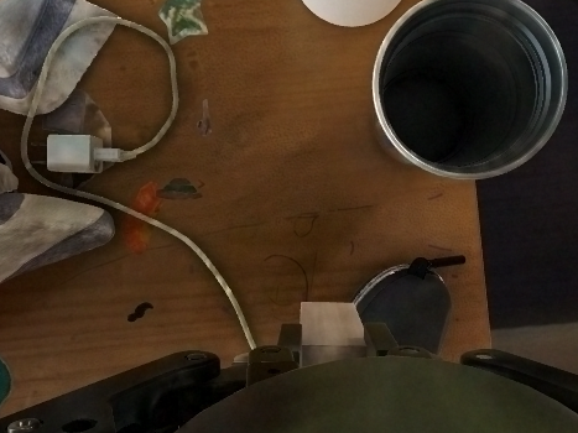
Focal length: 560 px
measured depth of the spot at pixel (264, 302) - 40.9 centimeters
the white charger at pixel (71, 146) z-depth - 38.2 centimeters
the spot at pixel (69, 354) distance to camera - 41.3 centimeters
the white cable at pixel (177, 234) → the white charger at pixel (71, 146) length - 9.3 centimeters
the white cable at pixel (177, 234) distance from lens - 40.4 centimeters
camera range to the metallic tumbler at pixel (475, 121) - 38.1 centimeters
distance from camera to the spot at pixel (546, 139) - 27.8 centimeters
